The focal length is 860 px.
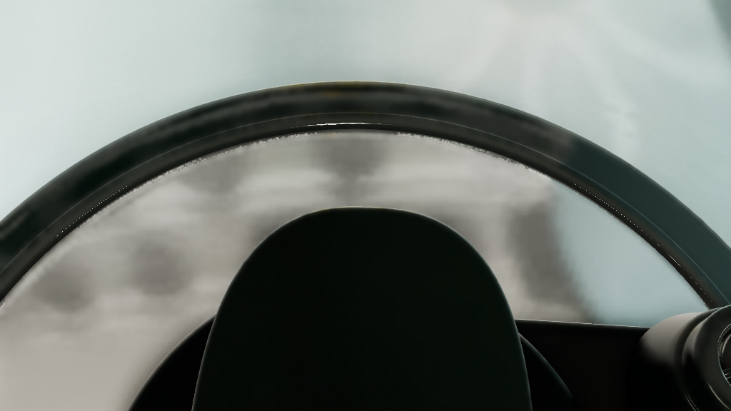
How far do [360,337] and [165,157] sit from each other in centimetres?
9.7

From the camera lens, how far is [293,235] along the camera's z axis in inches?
6.39

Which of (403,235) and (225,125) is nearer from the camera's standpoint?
(403,235)

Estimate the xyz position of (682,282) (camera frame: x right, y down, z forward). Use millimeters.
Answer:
(77, 19, 210)

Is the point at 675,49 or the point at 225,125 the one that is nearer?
the point at 225,125

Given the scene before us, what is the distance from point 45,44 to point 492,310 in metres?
0.195

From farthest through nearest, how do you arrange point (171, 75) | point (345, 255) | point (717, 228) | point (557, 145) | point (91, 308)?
1. point (171, 75)
2. point (717, 228)
3. point (557, 145)
4. point (91, 308)
5. point (345, 255)

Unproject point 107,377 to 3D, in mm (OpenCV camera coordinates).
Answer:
(-58, 39, 193)

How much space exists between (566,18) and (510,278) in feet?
0.401

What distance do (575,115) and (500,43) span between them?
0.036 metres

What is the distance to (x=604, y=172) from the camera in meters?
0.225

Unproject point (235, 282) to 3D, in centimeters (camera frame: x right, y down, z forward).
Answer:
(-2.4, 1.4, 15.8)

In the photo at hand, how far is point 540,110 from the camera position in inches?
10.81

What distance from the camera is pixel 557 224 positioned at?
0.702 feet

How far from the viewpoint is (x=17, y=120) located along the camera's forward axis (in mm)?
270

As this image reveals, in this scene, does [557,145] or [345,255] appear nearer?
[345,255]

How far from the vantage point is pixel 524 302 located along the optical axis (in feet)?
0.663

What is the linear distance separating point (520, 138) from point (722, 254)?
2.29 inches

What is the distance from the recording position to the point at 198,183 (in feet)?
0.716

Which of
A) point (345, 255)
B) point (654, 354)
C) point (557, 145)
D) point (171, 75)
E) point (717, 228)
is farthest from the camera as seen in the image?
point (171, 75)

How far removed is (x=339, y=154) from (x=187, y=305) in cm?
5.5

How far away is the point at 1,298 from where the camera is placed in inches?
8.16

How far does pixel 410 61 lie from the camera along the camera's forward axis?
0.282 metres
